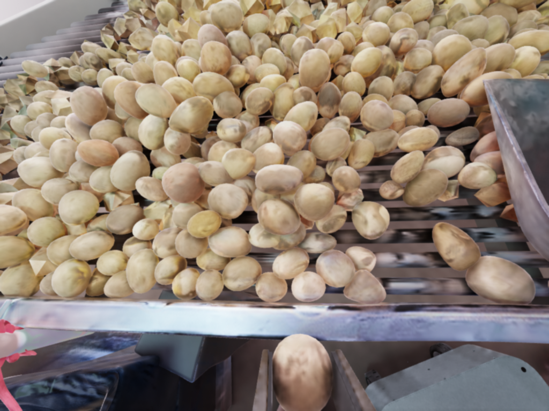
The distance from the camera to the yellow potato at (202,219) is 221mm.
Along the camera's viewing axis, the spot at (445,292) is 234mm out.
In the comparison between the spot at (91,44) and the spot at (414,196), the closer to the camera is the spot at (414,196).
